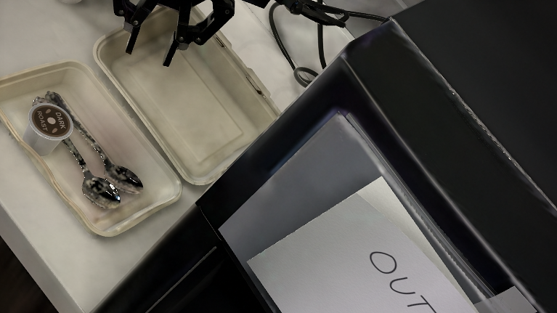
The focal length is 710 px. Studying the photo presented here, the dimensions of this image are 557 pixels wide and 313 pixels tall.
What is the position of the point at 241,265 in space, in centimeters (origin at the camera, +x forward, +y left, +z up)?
(55.2, 2.9, -8.4)

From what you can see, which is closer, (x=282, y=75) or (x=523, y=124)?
(x=523, y=124)

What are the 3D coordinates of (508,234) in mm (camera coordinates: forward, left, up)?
(437, -141, -48)

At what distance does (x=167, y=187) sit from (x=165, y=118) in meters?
0.115

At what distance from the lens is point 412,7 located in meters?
0.524

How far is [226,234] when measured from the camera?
1.808 feet

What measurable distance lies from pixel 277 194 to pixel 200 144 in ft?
1.470

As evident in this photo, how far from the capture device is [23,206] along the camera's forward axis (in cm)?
76.6

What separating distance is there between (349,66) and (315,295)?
0.159 m

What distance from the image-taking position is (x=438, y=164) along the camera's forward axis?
1.440 feet

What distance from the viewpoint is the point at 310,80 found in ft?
3.779

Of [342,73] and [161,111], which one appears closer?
[342,73]

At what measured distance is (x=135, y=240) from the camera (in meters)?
0.823

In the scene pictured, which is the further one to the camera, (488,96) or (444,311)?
(488,96)

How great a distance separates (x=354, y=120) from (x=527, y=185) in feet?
0.422

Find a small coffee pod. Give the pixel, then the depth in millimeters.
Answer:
(46, 130), 778 millimeters

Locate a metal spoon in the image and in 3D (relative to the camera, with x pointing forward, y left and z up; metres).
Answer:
(123, 182), at (0.850, 0.184, -0.031)

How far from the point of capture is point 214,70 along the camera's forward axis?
976mm

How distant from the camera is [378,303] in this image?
46.2cm
